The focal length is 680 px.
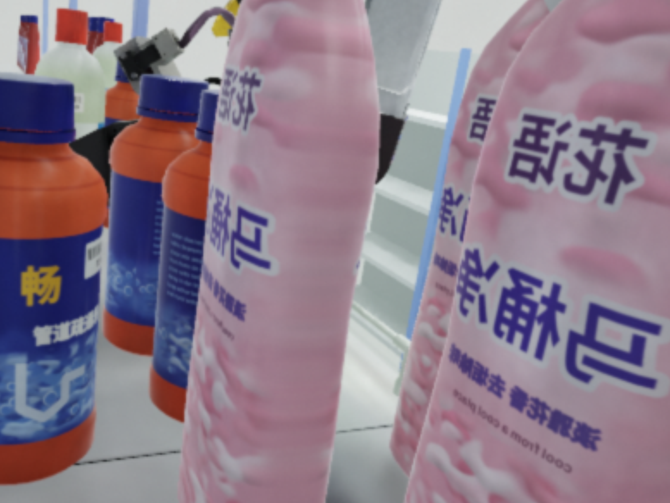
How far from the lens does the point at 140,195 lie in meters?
0.384

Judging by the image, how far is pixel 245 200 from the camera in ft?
0.687

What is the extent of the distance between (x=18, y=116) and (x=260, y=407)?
0.142 meters

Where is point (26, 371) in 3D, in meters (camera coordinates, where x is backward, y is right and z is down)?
(-0.263, -0.124, 0.048)

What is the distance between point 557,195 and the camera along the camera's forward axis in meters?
0.175

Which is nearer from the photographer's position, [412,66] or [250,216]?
[250,216]

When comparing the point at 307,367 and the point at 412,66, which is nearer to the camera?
the point at 307,367

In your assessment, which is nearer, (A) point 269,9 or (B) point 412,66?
(A) point 269,9

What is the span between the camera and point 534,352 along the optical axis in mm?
181

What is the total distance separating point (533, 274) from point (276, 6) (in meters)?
0.107

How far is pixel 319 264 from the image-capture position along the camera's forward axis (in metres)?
0.207

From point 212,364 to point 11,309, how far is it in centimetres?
8.6

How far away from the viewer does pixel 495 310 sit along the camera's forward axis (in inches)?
7.57

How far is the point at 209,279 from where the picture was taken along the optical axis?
0.241m

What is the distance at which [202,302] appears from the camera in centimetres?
24.9

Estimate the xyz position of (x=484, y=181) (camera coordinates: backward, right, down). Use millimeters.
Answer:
(-198, 42, -20)

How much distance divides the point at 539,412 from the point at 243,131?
4.61 inches

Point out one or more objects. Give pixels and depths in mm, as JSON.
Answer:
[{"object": "orange bottle", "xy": [19, 169], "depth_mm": 246}, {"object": "pink bottle", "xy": [267, 143], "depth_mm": 199}]
